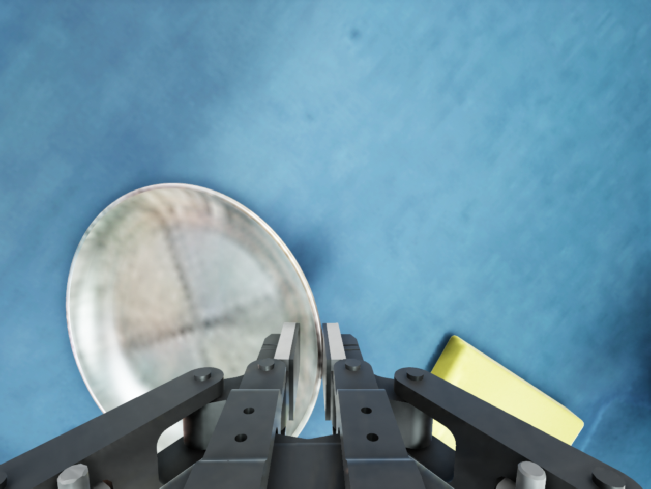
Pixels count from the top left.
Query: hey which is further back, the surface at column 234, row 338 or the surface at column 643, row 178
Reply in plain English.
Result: Given the surface at column 234, row 338 and the surface at column 643, row 178, the farther one from the lens is the surface at column 643, row 178.
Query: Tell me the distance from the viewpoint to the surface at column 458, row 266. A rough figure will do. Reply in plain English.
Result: From where the picture was taken, the surface at column 458, row 266 is about 8 in away.
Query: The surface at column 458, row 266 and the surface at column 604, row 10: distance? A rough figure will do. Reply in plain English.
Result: A straight line from the surface at column 458, row 266 to the surface at column 604, row 10 would be 6 in long.
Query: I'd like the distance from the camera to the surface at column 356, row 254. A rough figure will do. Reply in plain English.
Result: Along the camera's viewing axis, the surface at column 356, row 254 is 8 in out.
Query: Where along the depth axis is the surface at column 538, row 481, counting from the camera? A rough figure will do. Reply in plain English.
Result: Measured from the camera, the surface at column 538, row 481 is 3 in away.
